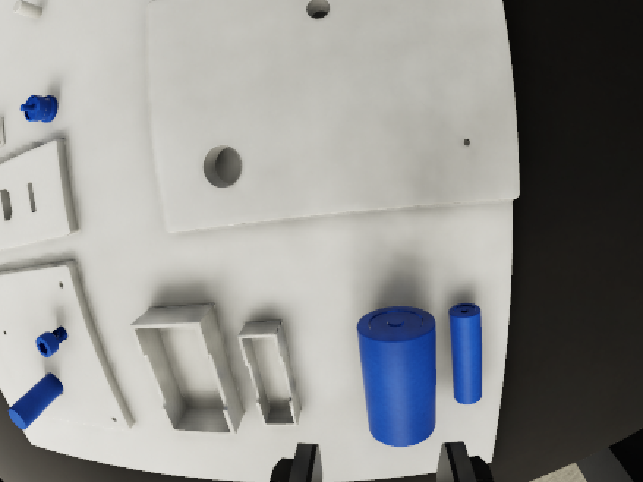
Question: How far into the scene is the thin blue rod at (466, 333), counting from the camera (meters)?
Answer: Roughly 0.147 meters.

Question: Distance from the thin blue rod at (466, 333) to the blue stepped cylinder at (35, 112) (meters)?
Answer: Roughly 0.238 meters.

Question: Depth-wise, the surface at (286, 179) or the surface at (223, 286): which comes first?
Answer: The surface at (286, 179).

